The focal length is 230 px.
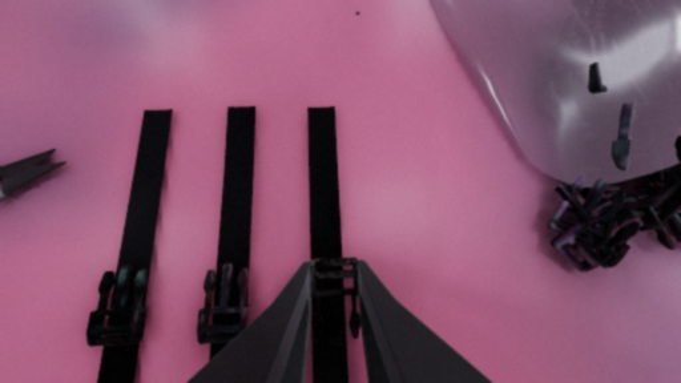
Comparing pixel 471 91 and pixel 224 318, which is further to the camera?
pixel 471 91

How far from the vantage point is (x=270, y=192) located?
0.438 ft

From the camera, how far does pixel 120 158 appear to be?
136 mm

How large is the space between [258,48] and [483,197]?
0.565 ft

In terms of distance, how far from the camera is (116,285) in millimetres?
118

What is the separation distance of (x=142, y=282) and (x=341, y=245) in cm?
9.9

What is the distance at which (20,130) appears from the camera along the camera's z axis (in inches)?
5.48

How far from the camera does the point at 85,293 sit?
4.68 inches

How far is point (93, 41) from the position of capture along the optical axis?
0.510ft

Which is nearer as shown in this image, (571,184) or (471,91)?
(571,184)

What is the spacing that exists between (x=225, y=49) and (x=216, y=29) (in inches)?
0.72

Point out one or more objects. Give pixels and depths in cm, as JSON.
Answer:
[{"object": "black plastic buckle", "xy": [355, 323], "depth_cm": 10.0}, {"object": "black strap", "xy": [323, 121], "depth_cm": 14.2}]

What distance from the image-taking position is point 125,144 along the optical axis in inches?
5.46

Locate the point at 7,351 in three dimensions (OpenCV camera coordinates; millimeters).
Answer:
(-160, 77, 112)

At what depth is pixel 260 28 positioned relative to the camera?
16.1 centimetres

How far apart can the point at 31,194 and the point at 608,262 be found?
30.8cm

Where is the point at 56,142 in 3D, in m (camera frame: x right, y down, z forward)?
(-0.168, -0.029, 0.138)

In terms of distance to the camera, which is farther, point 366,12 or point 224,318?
point 366,12
